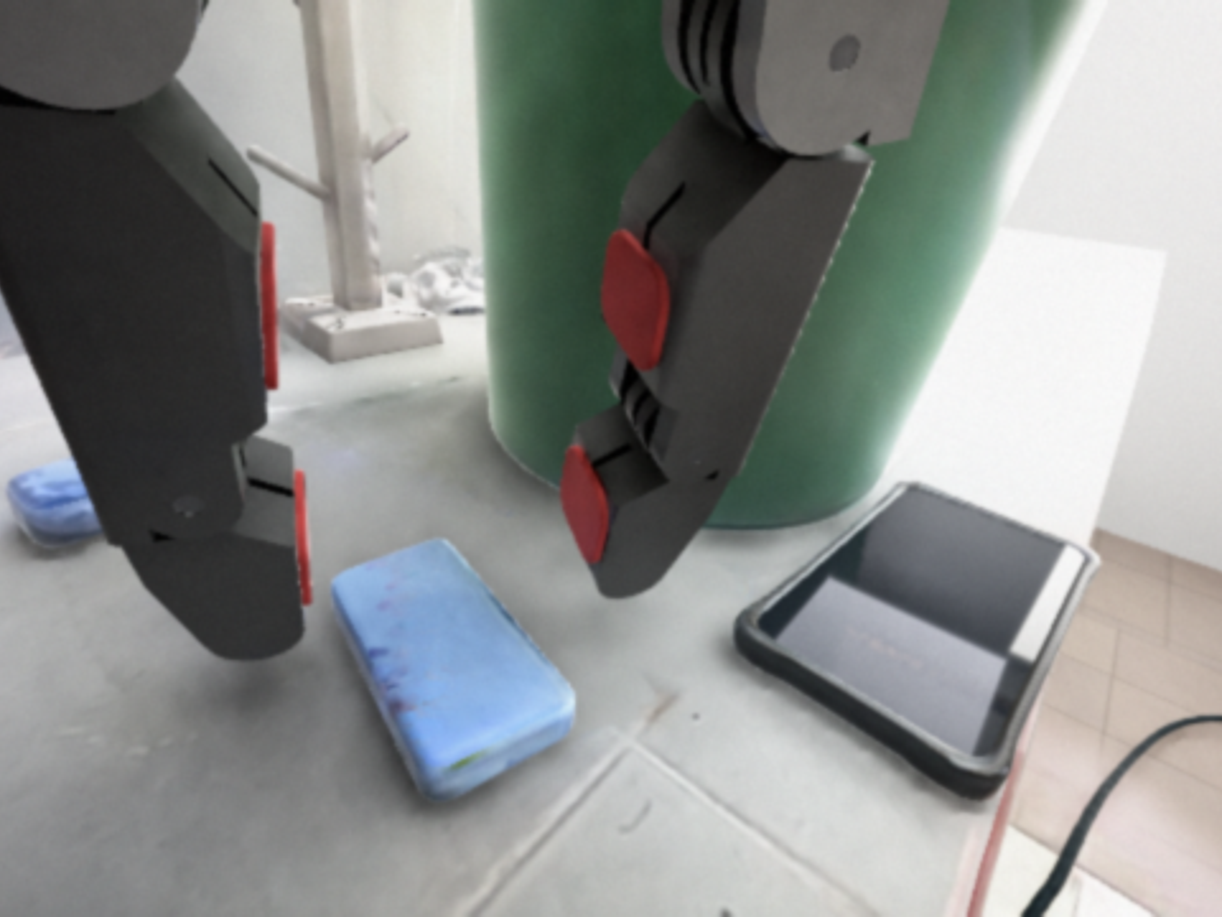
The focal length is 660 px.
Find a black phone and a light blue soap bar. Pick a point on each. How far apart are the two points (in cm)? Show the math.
Black phone: at (945, 661), depth ≈ 23.1 cm
Light blue soap bar: at (423, 615), depth ≈ 22.2 cm
Difference across the image ≈ 18.3 cm
Depth difference = 23.1 - 22.2 = 0.9 cm
Distance = √(difference across the image² + depth difference²) = √(18.3² + 0.9²) = 18.3 cm
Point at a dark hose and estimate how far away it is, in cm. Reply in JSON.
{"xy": [1080, 834], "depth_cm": 109.2}
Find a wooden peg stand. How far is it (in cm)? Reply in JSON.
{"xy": [342, 75], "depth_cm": 41.8}
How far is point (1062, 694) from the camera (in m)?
1.53
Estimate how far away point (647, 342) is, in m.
0.16
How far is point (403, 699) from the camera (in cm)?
19.2
